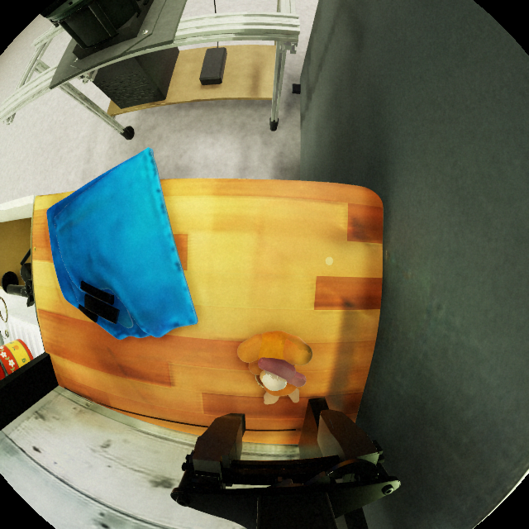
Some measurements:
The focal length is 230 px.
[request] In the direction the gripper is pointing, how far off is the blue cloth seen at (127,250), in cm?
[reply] ~4.0 centimetres
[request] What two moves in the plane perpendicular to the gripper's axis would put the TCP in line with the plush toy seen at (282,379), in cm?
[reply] right by 0.3 centimetres, up by 2.1 centimetres
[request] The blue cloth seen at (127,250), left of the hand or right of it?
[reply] left
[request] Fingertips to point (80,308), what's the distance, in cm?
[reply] ~20.9 centimetres
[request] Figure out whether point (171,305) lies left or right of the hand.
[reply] left
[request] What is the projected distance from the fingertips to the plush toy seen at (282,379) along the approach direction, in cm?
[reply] ~3.2 centimetres
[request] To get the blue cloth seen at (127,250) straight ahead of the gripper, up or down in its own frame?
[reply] up
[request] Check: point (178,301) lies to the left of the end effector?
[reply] yes
